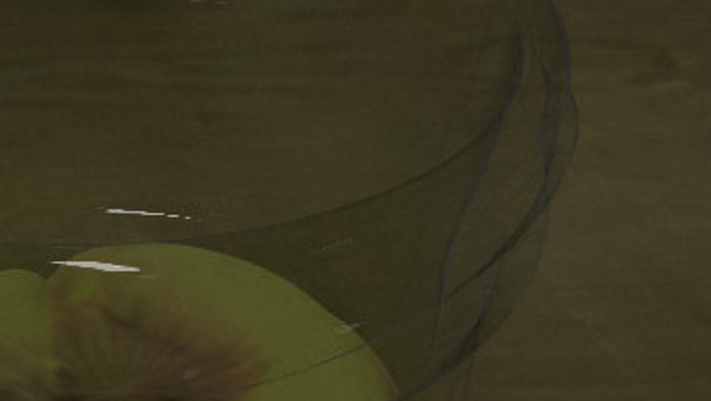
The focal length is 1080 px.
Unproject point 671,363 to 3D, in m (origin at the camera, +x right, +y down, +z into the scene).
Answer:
(0.065, 0.034, 0.229)

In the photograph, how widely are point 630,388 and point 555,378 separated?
0.01 m

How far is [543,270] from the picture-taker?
0.25 m

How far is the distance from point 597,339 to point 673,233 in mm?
48

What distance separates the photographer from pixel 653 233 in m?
0.27

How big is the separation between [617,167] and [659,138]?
0.87 inches

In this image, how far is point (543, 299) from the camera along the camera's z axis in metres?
0.24

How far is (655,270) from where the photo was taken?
0.25 m

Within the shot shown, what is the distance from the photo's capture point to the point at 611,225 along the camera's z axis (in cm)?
26.6

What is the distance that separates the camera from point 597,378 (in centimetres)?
22.2

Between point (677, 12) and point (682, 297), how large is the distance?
15.4 cm

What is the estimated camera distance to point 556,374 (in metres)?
0.22

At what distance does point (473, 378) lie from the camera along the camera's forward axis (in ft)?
0.72

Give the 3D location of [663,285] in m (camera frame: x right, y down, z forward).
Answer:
(0.069, 0.019, 0.249)

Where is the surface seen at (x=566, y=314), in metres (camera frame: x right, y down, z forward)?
(0.045, 0.025, 0.238)

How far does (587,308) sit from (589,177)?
0.05 meters

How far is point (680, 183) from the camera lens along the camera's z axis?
0.28 metres
